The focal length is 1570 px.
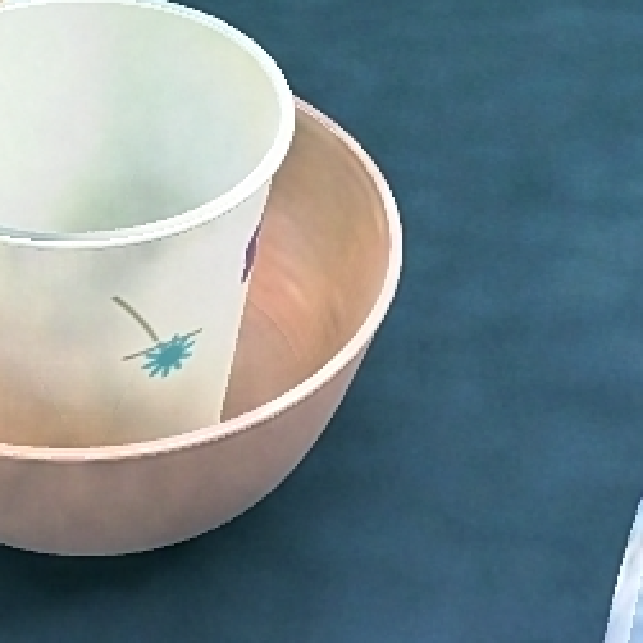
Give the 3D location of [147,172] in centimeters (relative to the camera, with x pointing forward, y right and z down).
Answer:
(33.1, -3.6, -3.1)

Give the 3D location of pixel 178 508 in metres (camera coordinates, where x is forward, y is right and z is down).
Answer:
(0.283, -0.026, 0.034)

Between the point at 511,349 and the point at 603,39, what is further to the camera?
the point at 603,39

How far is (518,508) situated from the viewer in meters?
0.332

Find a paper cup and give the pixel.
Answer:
(37,244)

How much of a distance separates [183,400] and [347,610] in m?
0.053

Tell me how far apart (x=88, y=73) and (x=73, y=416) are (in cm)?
7.1

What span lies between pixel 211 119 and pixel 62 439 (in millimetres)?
70

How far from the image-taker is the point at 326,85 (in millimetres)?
443

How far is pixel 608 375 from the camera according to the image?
0.363 m

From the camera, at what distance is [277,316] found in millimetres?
352

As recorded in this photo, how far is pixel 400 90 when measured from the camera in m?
0.443

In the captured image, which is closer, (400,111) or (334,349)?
(334,349)

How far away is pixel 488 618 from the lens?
31.0 centimetres

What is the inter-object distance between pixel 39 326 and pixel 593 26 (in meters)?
0.253

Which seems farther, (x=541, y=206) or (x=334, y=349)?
(x=541, y=206)

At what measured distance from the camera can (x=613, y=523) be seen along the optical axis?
0.330 metres

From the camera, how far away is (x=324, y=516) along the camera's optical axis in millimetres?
328
